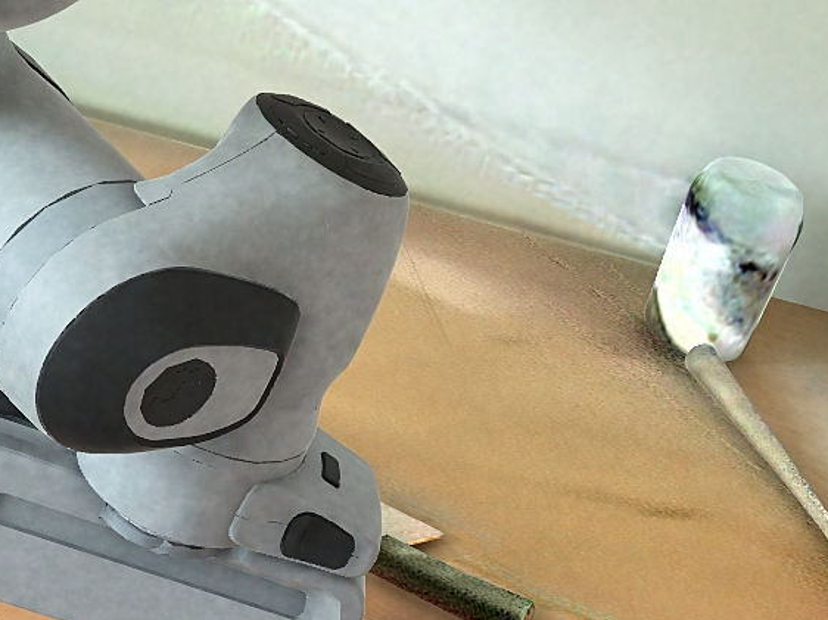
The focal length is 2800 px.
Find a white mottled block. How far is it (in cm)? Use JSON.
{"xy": [759, 211], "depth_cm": 185.2}
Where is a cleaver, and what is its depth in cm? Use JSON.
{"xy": [503, 606], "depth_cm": 156.6}
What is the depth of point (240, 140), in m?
1.067
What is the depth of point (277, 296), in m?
1.065
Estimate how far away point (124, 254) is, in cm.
101.9
